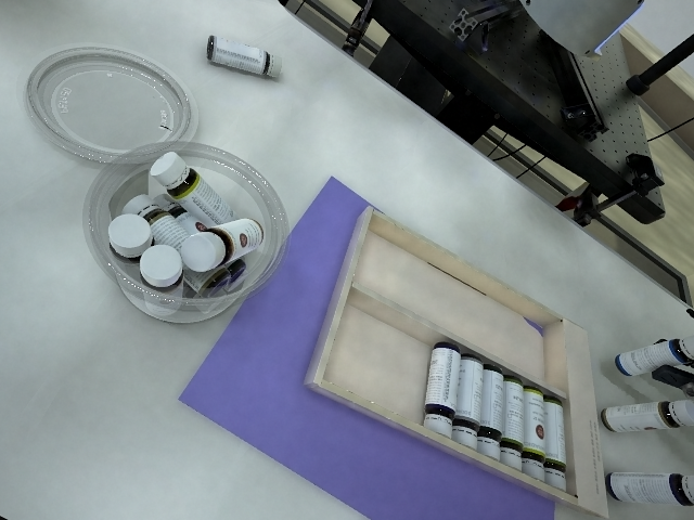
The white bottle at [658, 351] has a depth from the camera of 0.41 m.
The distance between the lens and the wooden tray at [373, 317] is 0.35 m.
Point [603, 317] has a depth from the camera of 0.52 m.
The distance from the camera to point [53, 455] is 0.20 m.
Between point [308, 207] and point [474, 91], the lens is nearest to point [308, 207].
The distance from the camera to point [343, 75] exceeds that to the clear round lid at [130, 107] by 0.17 m.
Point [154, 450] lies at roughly 0.23 m from the camera.
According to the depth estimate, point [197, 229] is 0.26 m from the camera.
